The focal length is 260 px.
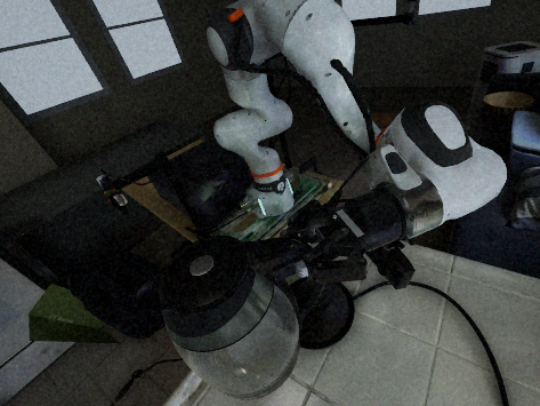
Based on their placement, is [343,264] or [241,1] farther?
[241,1]

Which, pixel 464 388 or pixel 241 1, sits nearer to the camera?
pixel 464 388

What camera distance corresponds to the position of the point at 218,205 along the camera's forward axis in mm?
1045

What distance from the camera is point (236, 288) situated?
272mm

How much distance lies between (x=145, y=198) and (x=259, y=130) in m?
0.902

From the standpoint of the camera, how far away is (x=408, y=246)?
55.8 cm

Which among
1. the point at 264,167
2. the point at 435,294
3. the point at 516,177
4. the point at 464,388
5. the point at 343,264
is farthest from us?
the point at 516,177

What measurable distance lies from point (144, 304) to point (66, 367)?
186.3cm

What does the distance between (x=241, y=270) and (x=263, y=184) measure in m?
0.651

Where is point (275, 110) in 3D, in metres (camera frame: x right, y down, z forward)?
(0.022, -0.275, 0.777)

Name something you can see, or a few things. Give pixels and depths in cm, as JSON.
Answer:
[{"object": "glass kettle", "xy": [226, 317], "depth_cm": 26.8}, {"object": "black power cord", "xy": [450, 300], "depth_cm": 42.8}]

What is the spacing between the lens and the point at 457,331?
40.9 cm

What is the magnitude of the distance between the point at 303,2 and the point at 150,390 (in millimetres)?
1724

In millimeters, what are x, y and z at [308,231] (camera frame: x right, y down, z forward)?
(53, 38, 338)

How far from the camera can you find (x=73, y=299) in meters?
1.602

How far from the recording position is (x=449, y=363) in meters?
0.380

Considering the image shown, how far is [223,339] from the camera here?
274 millimetres

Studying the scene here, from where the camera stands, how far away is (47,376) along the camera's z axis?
5.267ft
